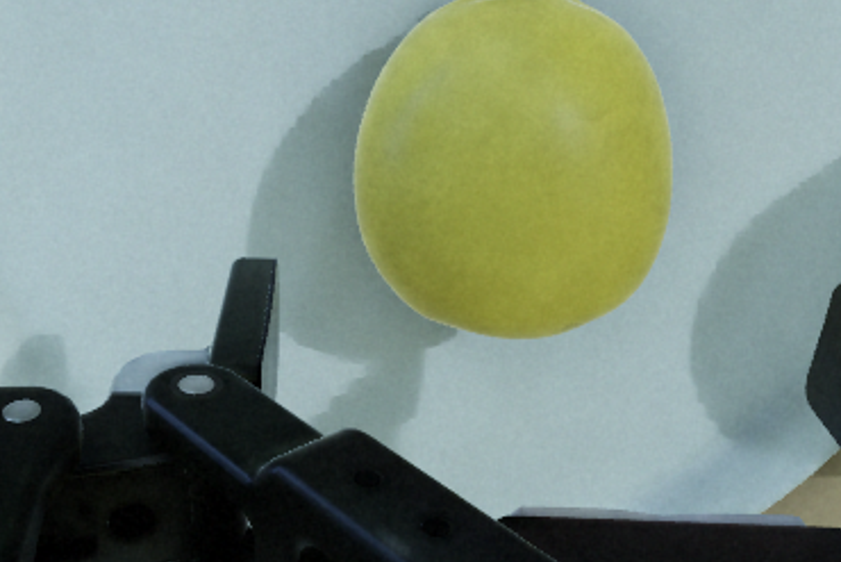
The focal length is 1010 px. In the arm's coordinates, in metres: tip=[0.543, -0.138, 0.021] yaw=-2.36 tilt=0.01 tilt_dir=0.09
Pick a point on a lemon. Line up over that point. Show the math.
Lemon: at (528, 114)
Spot straight below the gripper: (518, 234)
Gap right in the image: about -0.001 m
Gap up in the image: about 0.022 m
Image right, in the arm's axes = (cos(yaw), sin(yaw)) = (cos(-2.36), sin(-2.36)) = (-0.710, -0.704)
Image up, in the arm's axes = (-sin(yaw), cos(yaw)) = (0.704, -0.710)
Move = gap right * image right + gap up * image up = -0.001 * (-0.710, -0.704) + 0.022 * (0.704, -0.710) = (0.016, -0.015) m
Target = tip + move = (0.543, -0.138) + (0.016, -0.015) = (0.559, -0.153) m
Length of the move = sqrt(0.016^2 + (-0.015)^2) = 0.022 m
Lined up before moving (within 0.02 m)? 0.022 >= 0.02, so no
